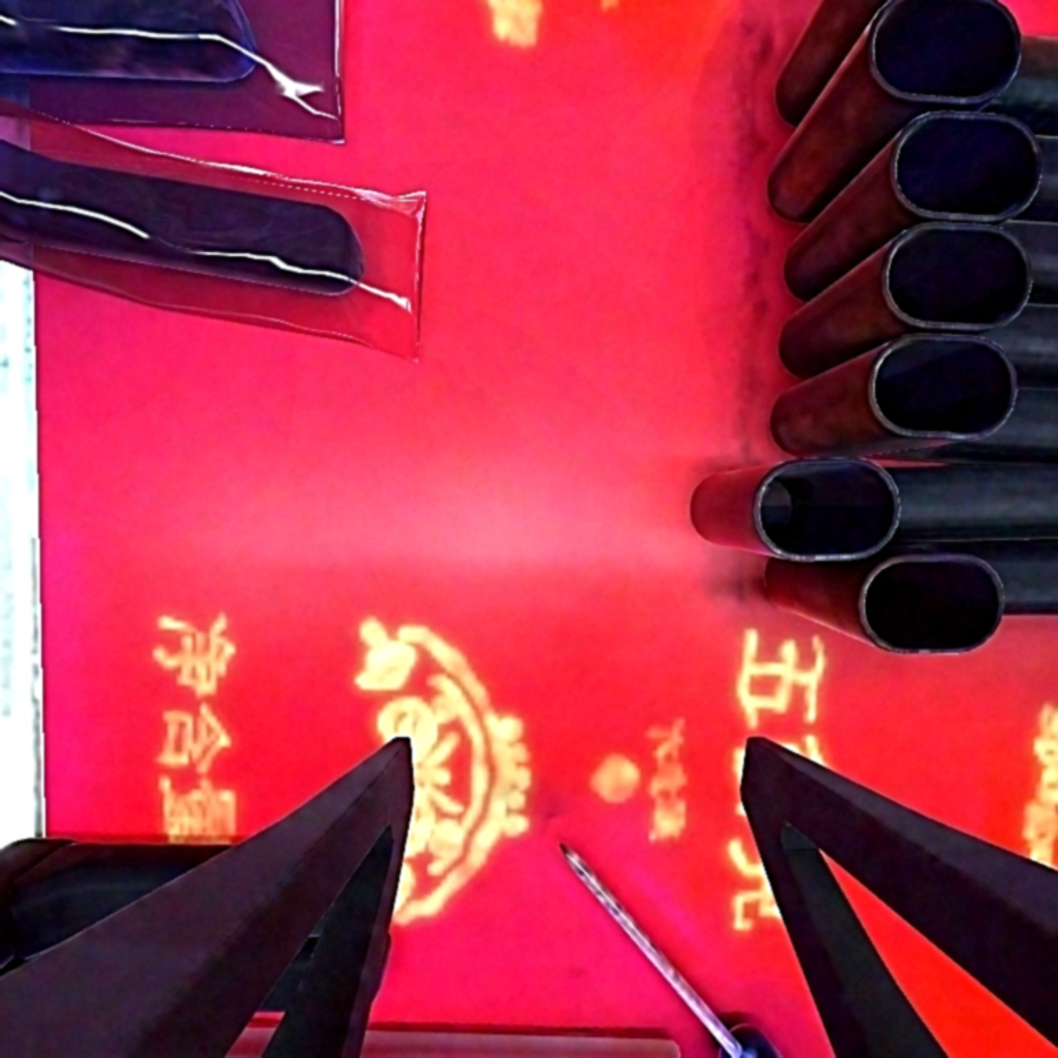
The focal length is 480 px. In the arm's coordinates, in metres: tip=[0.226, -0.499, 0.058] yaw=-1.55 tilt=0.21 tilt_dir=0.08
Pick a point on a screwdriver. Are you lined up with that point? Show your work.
Screwdriver: at (734, 1046)
Going straight down, the gripper lands at: (560, 655)
Gap right in the image ≈ 0.055 m
Gap up in the image ≈ -0.123 m
Image right, in the arm's axes = (cos(yaw), sin(yaw)) = (cos(-1.55), sin(-1.55)) = (0.021, -1.000)
Image up, in the arm's axes = (-sin(yaw), cos(yaw)) = (1.000, 0.021)
Move = gap right × image right + gap up × image up = 0.055 × (0.021, -1.000) + (-0.123) × (1.000, 0.021) = (-0.122, -0.058) m
Target = tip + move = (0.226, -0.499) + (-0.122, -0.058) = (0.104, -0.557) m
Distance to move = √((-0.122)² + (-0.058)²) = 0.135 m
Lined up (within 0.02 m)? 0.135 ≥ 0.02, so no
